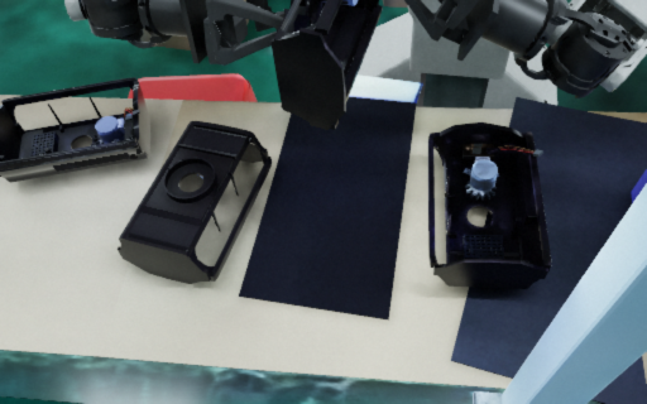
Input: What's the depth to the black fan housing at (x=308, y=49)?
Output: 18.4 inches
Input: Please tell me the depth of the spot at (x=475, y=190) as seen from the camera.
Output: 26.8 inches
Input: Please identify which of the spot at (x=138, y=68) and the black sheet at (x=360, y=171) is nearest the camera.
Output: the black sheet at (x=360, y=171)
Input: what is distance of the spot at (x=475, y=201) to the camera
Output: 27.0 inches
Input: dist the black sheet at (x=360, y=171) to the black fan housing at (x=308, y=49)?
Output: 11.2 inches
